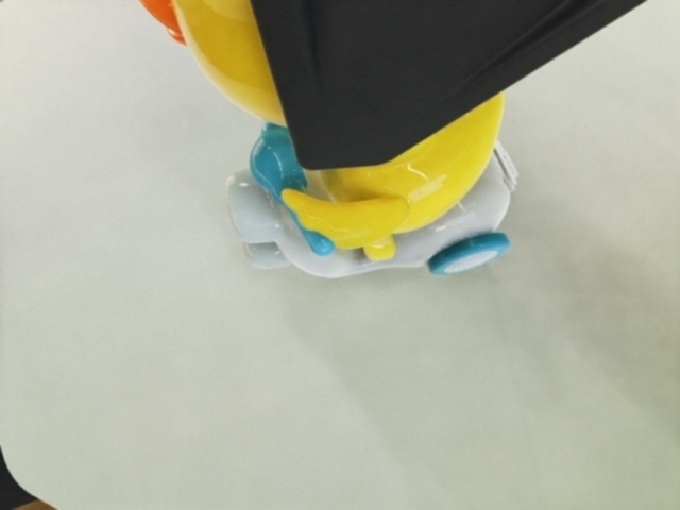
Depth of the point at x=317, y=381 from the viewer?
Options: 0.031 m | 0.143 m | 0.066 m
0.143 m
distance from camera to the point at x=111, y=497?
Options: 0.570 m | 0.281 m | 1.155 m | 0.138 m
0.138 m
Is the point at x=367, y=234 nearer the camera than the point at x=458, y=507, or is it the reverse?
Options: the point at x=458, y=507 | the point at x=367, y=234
the point at x=367, y=234
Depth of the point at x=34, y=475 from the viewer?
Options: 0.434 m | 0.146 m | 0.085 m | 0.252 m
0.146 m
